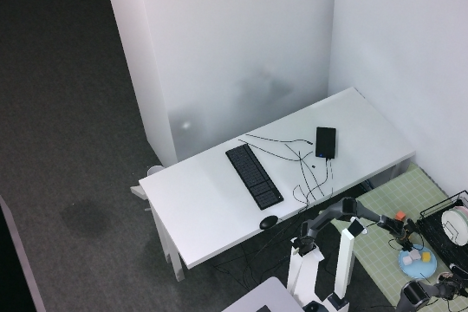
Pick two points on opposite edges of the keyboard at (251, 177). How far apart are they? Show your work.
True span ≈ 13.9 cm
Opposite edges: (243, 183), (265, 169)
Span in pixels = √((265 - 243)² + (183 - 169)²) = 26 px
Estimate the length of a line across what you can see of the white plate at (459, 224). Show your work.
True span ≈ 18.3 cm
Opposite edges: (444, 211), (466, 243)
Span in pixels = √((466 - 444)² + (243 - 211)²) = 39 px
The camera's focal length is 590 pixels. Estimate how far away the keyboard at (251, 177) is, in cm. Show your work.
Distance = focal length × true span / span in pixels = 590 × 13.9 / 26 = 315.4 cm
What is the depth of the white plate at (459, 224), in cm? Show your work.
Distance = focal length × true span / span in pixels = 590 × 18.3 / 39 = 276.8 cm
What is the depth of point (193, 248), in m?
2.893
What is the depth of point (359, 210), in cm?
257.9
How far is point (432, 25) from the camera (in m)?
2.733
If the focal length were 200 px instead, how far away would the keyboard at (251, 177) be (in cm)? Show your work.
Distance = focal length × true span / span in pixels = 200 × 13.9 / 26 = 106.9 cm
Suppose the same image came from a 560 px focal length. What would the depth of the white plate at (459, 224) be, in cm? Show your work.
Distance = focal length × true span / span in pixels = 560 × 18.3 / 39 = 262.8 cm
